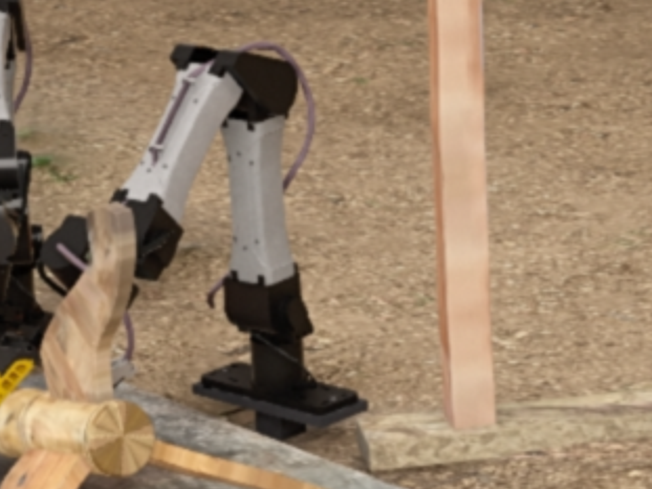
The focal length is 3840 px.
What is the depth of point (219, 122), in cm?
429.1
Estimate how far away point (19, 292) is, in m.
4.748
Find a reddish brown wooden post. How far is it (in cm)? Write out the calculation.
Pixel: (470, 374)
Edges: (430, 88), (484, 86)
Apparent size = sqrt((484 - 430)^2 + (88 - 86)^2) = 54 px
Actual size: about 6.0 cm
Distance from the camera = focal length * actual size / apparent size = 3840 * 6.0 / 54 = 426.7 cm
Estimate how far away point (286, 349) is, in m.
4.463
